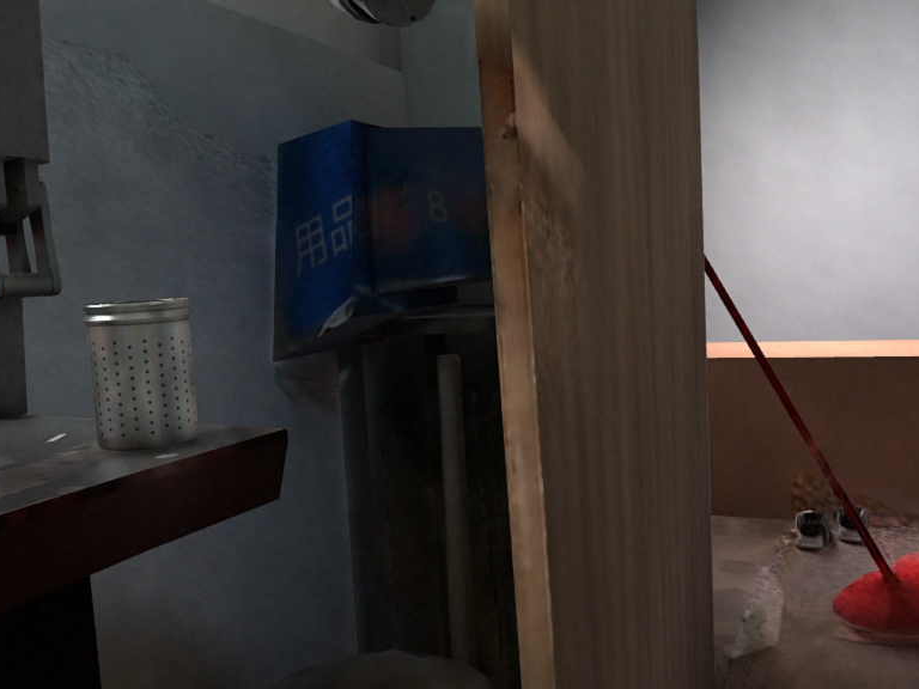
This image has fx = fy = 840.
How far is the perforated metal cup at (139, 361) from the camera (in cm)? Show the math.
Actual size ≈ 5.4 cm
Edges: (135, 300), (147, 449)
Apparent size = √((147 - 135)² + (449 - 300)²) = 149 px
Distance from the camera = focal length × actual size / apparent size = 840 × 5.4 / 149 = 30.4 cm
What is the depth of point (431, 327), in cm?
130.7
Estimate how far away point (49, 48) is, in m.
0.957
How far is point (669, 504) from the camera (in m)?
1.213
